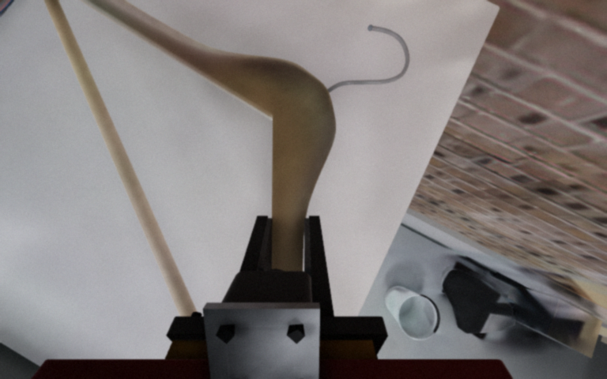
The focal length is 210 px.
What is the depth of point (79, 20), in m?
0.215
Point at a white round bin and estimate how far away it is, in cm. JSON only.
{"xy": [425, 320], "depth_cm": 142.3}
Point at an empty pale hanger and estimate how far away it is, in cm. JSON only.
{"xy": [287, 102], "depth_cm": 14.6}
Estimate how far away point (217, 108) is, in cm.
20.5
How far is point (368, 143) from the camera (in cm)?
20.4
